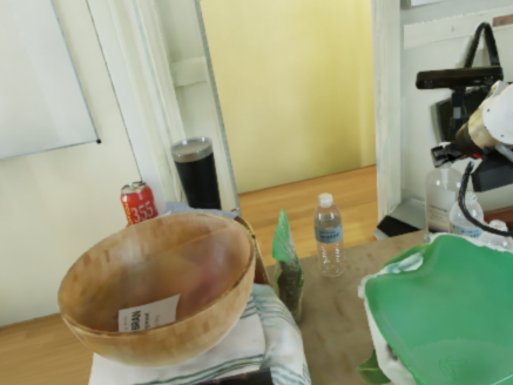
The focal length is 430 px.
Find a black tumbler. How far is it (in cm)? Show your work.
Position in the image: (194, 175)
Opposite edges: (182, 184), (217, 176)
Size in pixels = √((217 - 182)² + (184 - 176)²) = 36 px
True size ≈ 7.7 cm
Distance from the camera = focal length · true size / size in pixels = 430 · 7.7 / 36 = 92.0 cm
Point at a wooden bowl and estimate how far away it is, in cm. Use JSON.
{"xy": [207, 272], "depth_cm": 73.1}
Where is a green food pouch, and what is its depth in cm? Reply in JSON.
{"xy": [291, 269], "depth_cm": 79.3}
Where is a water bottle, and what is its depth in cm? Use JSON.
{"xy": [336, 259], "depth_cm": 94.4}
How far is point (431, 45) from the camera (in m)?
2.099
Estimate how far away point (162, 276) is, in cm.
73.9
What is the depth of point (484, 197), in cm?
255.8
